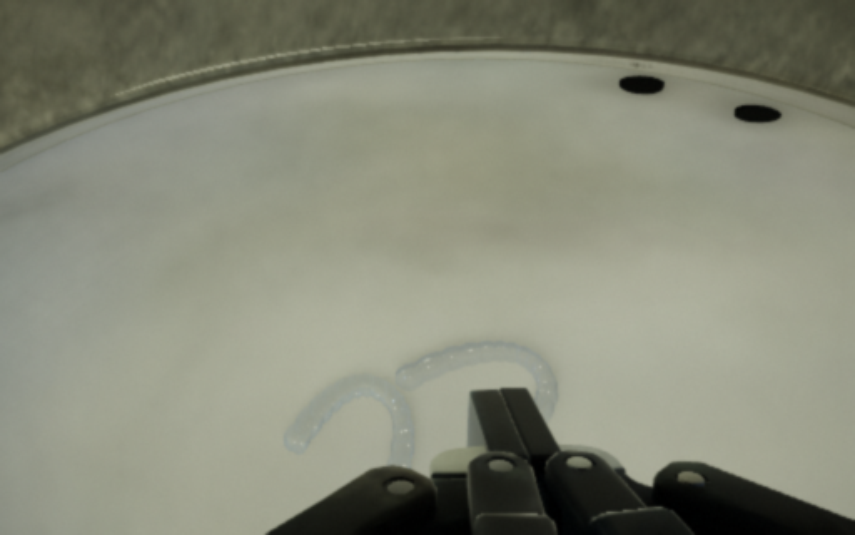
Along the approach axis only, how far from the fingertips to pixel (122,291)?
Close to 65 millimeters.
Along the approach axis only, how far from the fingertips to the clear mouth guard located at (426,370)?
Close to 105 millimeters.
Along the approach axis only, how far from the fingertips to pixel (55,341)?
Close to 63 millimeters.
Along the approach axis only, how far from the fingertips to pixel (578,266)?
Close to 87 millimeters.
How far do the fingertips need to slide left or right to match up with the clear mouth guard located at (426,370)?
Close to 9 millimeters left.
Do the fingers need to come up or go down in the wrist cam's view to aim at pixel (122,291)?
Up, toward pixel (122,291).
